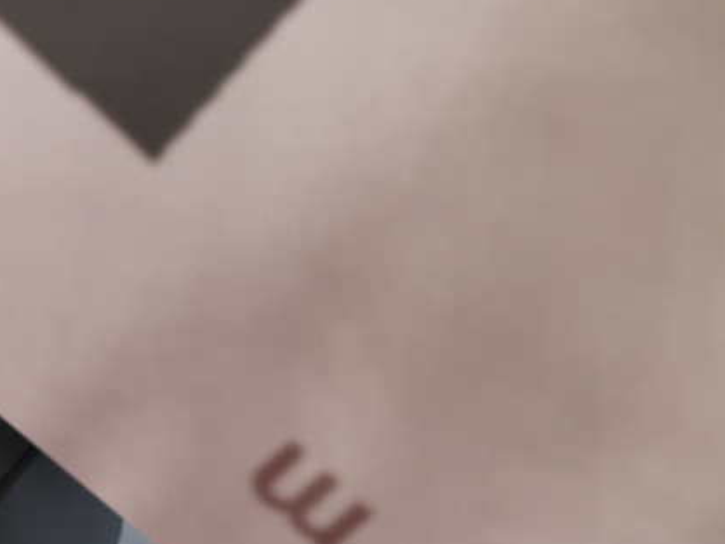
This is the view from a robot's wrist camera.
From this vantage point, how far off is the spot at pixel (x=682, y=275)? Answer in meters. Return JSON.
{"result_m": 0.109}

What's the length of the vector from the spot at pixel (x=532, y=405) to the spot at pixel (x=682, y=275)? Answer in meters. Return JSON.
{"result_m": 0.018}

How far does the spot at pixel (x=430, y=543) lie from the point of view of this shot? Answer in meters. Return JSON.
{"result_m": 0.119}

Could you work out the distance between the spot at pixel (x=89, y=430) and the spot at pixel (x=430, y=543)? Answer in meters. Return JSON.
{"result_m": 0.034}

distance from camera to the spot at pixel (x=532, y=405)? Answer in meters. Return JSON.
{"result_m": 0.114}

